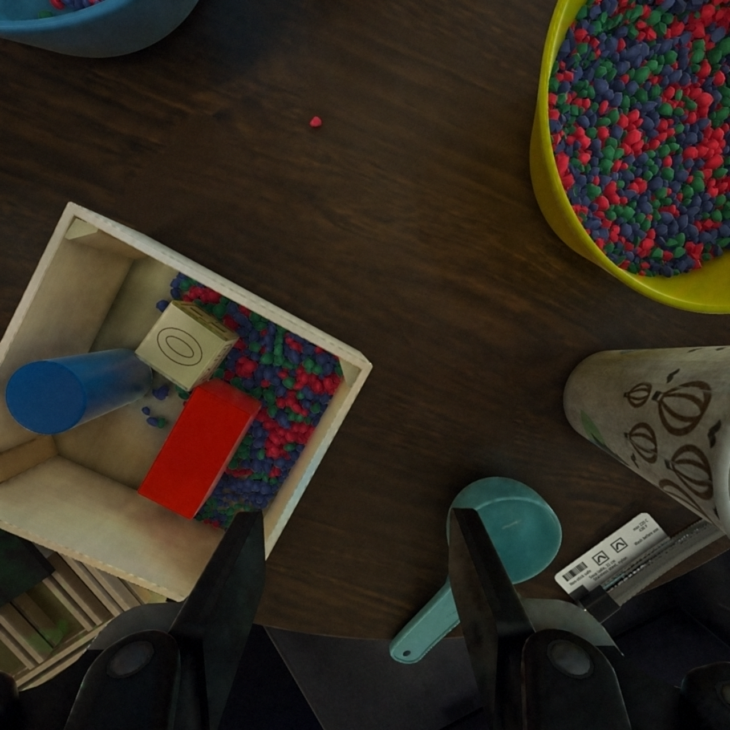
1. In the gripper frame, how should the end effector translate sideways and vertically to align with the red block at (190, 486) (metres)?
The gripper should go 0.080m left and 0.027m down.
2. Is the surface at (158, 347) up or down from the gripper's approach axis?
Move up.
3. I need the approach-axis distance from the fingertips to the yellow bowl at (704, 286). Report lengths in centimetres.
10.2cm forward.
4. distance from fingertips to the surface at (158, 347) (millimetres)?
Estimated at 130mm.
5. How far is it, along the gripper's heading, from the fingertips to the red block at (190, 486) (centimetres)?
8.0cm forward.
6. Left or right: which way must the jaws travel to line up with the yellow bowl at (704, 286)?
Right, as far as I can tell.
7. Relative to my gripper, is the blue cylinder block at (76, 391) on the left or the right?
Hmm, left.
